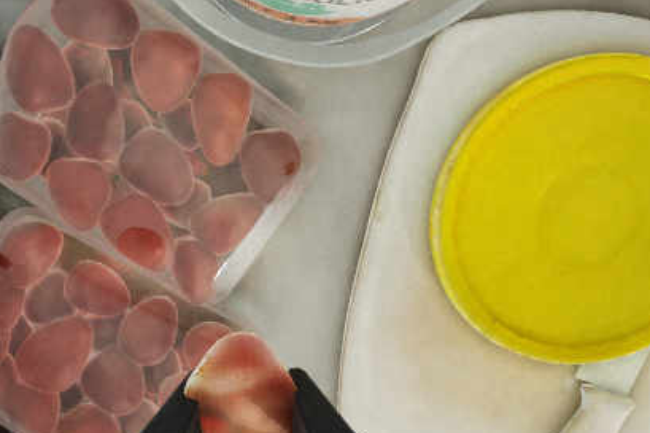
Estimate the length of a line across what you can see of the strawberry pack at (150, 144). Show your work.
Actual span ≈ 14.7 cm
Edges: (6, 39), (272, 233)
Span in the image = √((272 - 6)² + (233 - 39)²) = 329 px
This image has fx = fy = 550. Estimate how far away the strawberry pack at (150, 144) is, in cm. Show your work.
Depth = focal length · actual span / span in the image = 550 · 14.7 / 329 = 24.6 cm
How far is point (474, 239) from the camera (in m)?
0.30
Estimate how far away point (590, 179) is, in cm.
29.0
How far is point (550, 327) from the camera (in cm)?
30.9
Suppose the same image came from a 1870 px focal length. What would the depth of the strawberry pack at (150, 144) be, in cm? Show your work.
Depth = focal length · actual span / span in the image = 1870 · 14.7 / 329 = 83.6 cm
